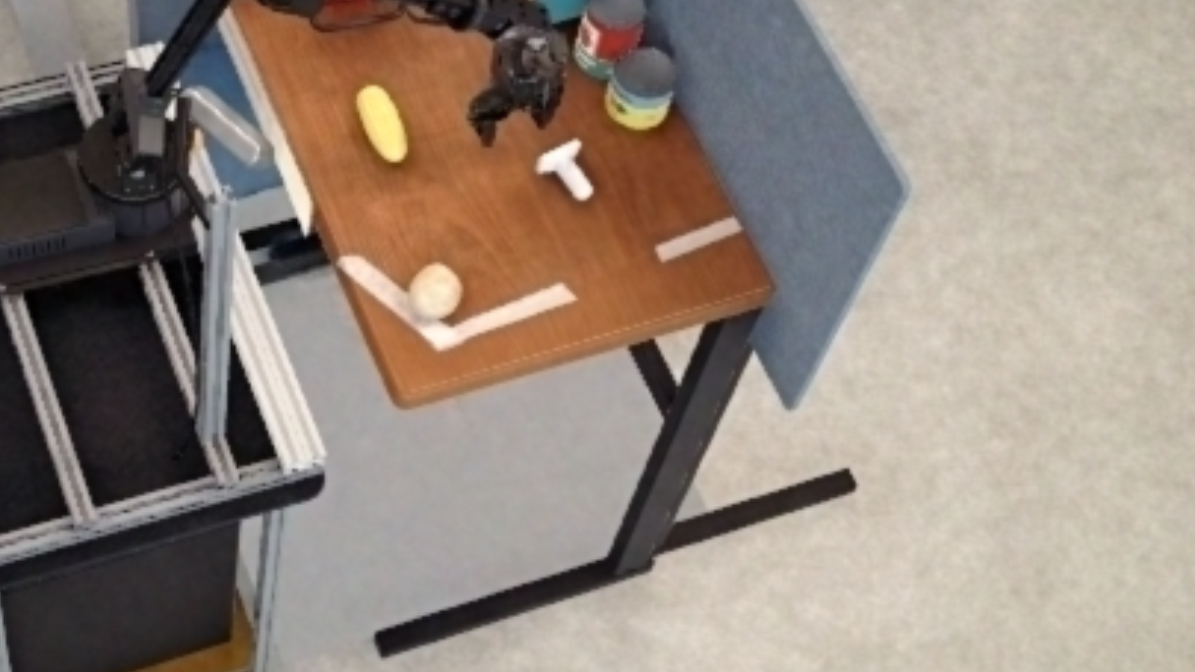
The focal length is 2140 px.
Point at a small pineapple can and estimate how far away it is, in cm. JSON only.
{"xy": [635, 107], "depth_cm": 211.6}
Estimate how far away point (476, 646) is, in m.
2.562
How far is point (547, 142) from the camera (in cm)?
212.6
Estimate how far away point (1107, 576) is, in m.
2.688
